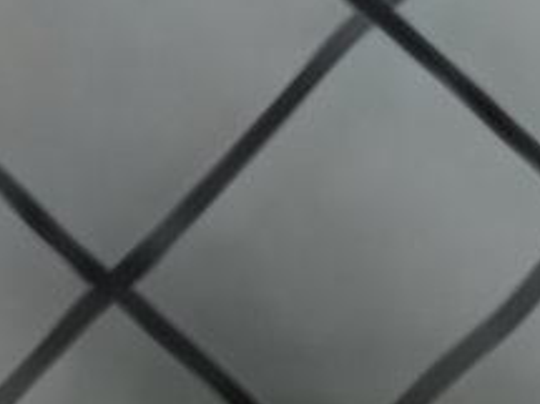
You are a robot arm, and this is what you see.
Given 400 millimetres, is the point at (x=36, y=355) nearer the camera than that? yes
Distance of the point at (x=139, y=101) from the lens? Measure in mm. Maybe 160 millimetres.
I want to know how far the point at (x=18, y=212) is from the camera. Measure in mm. That's 160 millimetres.
the depth at the point at (x=28, y=352)? Measure in mm. Roughly 160 millimetres.
Determine whether the point at (x=259, y=74) is located at a distance greater than 90 millimetres from the camera. yes
Given 400 millimetres, is the point at (x=71, y=284) nearer the camera than that? yes
